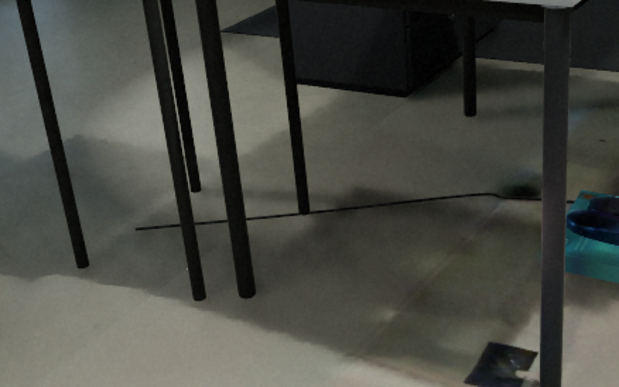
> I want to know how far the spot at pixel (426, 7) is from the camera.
approximately 1.53 m
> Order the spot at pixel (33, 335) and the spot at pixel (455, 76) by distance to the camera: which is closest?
the spot at pixel (33, 335)
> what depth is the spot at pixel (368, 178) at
approximately 2.59 m
